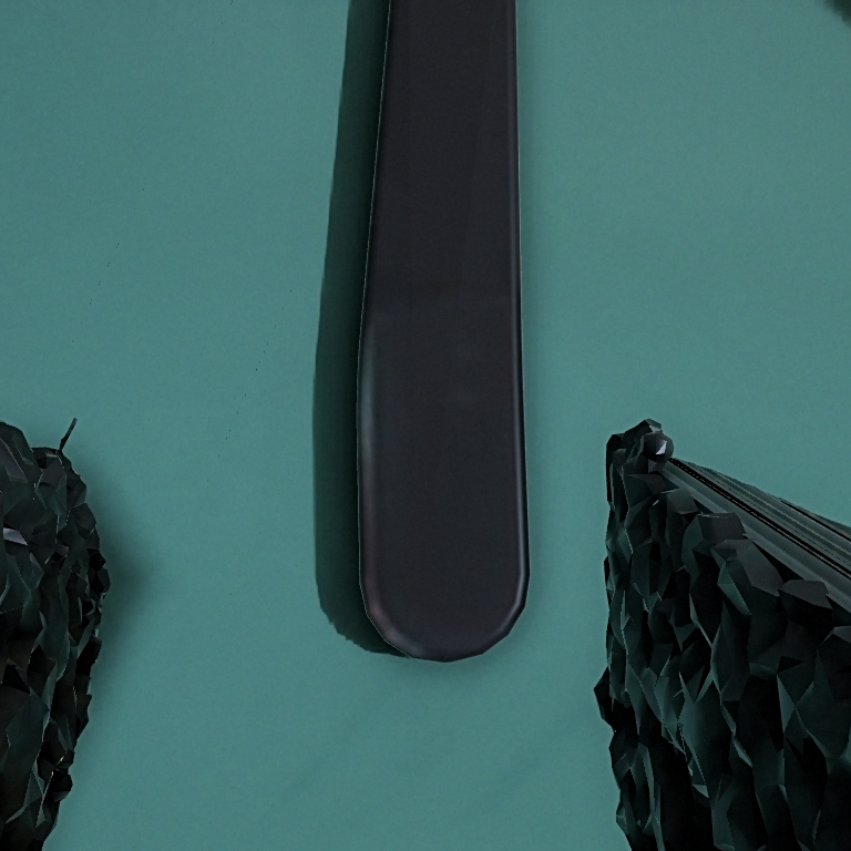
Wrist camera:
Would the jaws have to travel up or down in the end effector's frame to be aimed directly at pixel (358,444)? down
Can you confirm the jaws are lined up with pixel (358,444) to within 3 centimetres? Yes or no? yes
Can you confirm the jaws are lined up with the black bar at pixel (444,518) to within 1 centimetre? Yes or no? no
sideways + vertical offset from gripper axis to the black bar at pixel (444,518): 0.7 centimetres to the right, 2.4 centimetres down
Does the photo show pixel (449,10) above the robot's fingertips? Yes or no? yes
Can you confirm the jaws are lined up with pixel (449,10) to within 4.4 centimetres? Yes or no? yes
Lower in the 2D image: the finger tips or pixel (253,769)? pixel (253,769)
